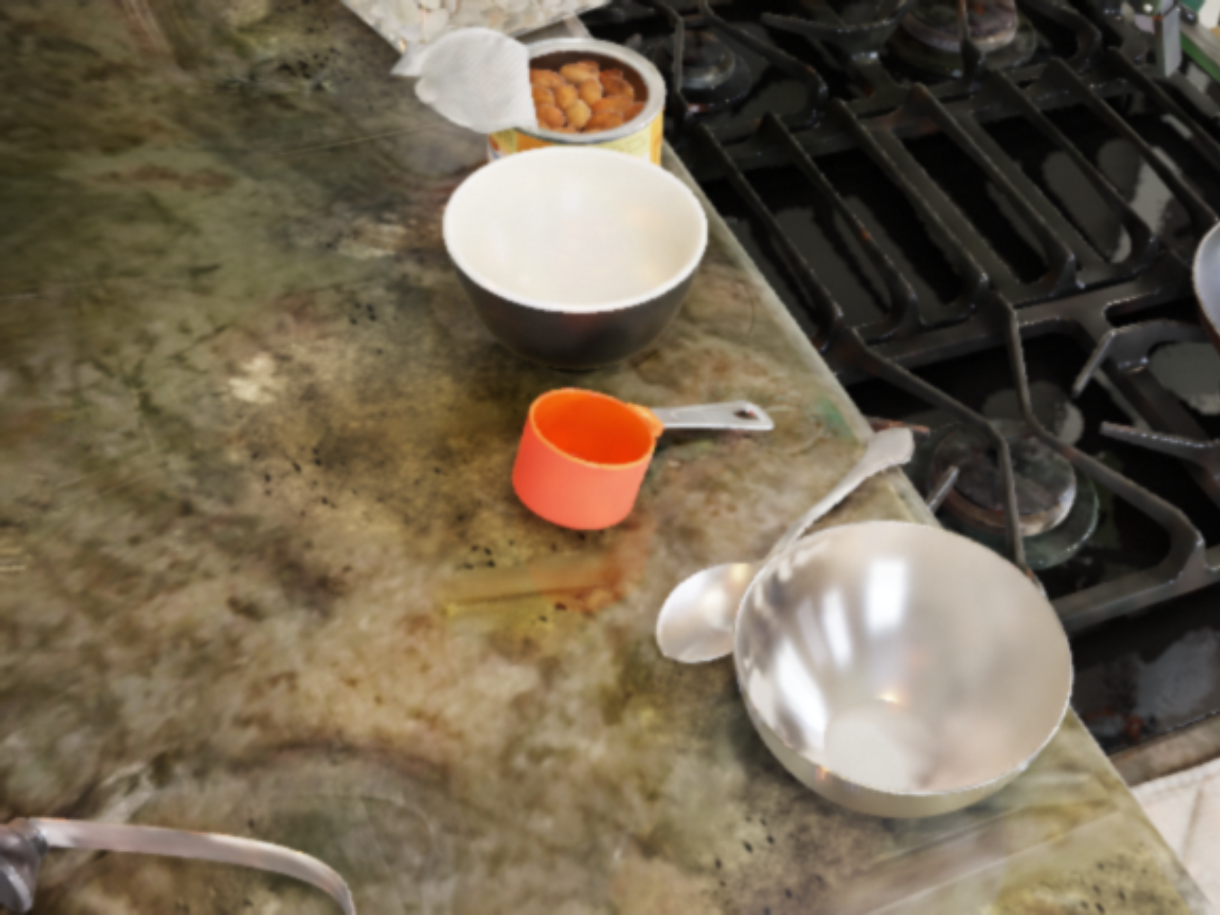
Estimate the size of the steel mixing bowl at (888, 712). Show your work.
Actual size ≈ 12.2 cm
Edges: (735, 669), (1071, 669)
Size in the image = 1071 - 735 = 336 px
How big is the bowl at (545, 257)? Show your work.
Actual size ≈ 11.4 cm
Edges: (453, 193), (680, 307)
Size in the image = √((680 - 453)² + (307 - 193)²) = 254 px
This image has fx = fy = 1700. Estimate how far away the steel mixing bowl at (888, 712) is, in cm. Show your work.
Depth = focal length · actual size / size in the image = 1700 · 12.2 / 336 = 61.7 cm
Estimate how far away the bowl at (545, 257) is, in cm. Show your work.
Depth = focal length · actual size / size in the image = 1700 · 11.4 / 254 = 76.3 cm
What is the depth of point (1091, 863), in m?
0.623
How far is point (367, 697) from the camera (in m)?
0.639
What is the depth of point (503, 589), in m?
0.682
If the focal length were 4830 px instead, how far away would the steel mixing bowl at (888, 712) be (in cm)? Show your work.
Depth = focal length · actual size / size in the image = 4830 · 12.2 / 336 = 175.4 cm
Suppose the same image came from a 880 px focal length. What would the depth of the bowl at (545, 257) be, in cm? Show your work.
Depth = focal length · actual size / size in the image = 880 · 11.4 / 254 = 39.5 cm
